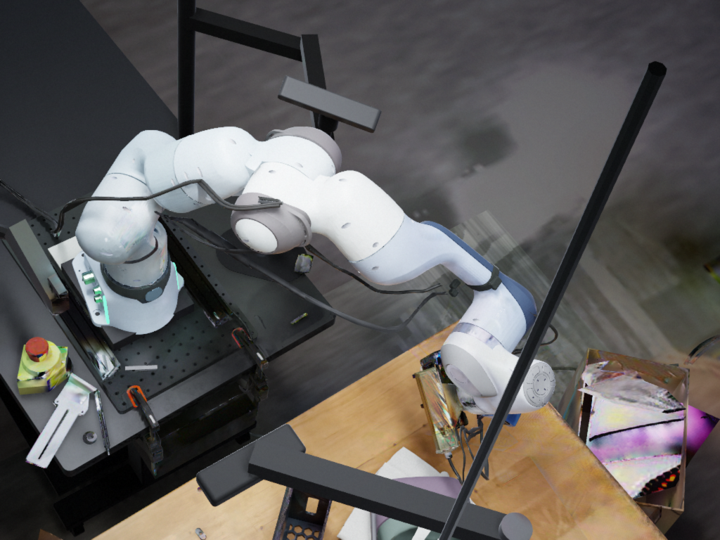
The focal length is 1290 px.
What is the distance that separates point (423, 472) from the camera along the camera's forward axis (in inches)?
90.82

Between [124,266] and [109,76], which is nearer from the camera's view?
[124,266]

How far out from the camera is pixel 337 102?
82.44 inches

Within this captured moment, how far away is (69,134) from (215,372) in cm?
63.4

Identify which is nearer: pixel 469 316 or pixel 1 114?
pixel 469 316

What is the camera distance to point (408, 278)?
1.916 meters

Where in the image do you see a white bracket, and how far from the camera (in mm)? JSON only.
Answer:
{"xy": [78, 391], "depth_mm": 2341}

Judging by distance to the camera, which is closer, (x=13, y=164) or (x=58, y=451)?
(x=58, y=451)

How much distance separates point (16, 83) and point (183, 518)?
1.057m

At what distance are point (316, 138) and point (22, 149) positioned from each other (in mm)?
943

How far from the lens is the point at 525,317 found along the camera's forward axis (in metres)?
2.017

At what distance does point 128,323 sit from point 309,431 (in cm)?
38.4

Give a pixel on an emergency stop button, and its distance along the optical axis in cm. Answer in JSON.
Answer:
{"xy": [40, 371], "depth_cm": 228.7}

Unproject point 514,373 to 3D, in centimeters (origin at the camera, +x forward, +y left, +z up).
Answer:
(30.6, -3.7, -2.5)

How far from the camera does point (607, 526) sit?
2.297 meters

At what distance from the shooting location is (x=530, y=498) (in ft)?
7.578

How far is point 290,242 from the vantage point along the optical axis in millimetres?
1867

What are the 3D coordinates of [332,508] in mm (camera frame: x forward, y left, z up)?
(2255, 47, -418)

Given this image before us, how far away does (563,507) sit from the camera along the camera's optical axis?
2.308 m
